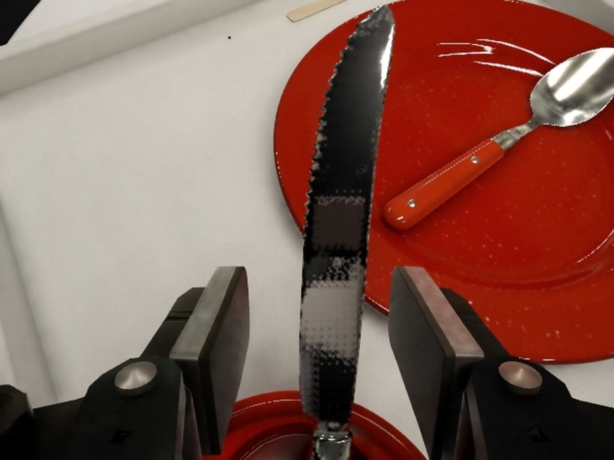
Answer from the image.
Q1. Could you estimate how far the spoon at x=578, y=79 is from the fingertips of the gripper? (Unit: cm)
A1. 26.8

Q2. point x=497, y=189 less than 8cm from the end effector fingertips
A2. no

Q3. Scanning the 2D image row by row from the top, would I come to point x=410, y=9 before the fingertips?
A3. yes

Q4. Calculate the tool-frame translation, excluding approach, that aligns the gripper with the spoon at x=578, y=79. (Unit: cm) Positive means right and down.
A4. [17.7, -5.9]

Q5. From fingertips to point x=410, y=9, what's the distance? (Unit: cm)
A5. 26.4

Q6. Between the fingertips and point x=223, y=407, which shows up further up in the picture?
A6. the fingertips

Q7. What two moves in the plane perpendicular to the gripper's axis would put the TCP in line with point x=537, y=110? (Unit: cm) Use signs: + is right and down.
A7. [15.0, -4.0]

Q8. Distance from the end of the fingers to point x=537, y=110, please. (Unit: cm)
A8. 24.0

